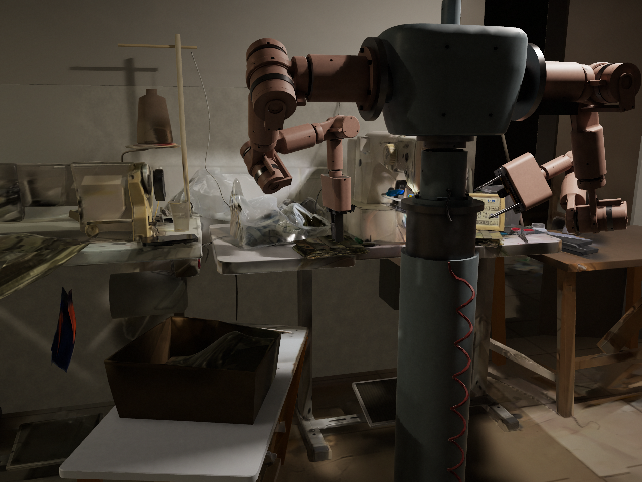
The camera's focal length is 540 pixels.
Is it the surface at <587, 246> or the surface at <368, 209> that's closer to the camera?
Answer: The surface at <368, 209>, by the look of it.
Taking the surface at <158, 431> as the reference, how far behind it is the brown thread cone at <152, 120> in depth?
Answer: Around 0.42 metres deeper.
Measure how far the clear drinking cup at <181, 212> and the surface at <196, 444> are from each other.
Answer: Approximately 0.83 metres.
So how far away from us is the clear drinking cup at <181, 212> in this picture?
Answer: About 1.73 metres.
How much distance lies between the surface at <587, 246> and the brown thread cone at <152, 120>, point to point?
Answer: Around 1.65 metres.
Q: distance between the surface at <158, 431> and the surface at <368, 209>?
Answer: My estimate is 0.94 metres.
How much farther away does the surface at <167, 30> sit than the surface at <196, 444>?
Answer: The surface at <167, 30> is farther by 0.86 metres.
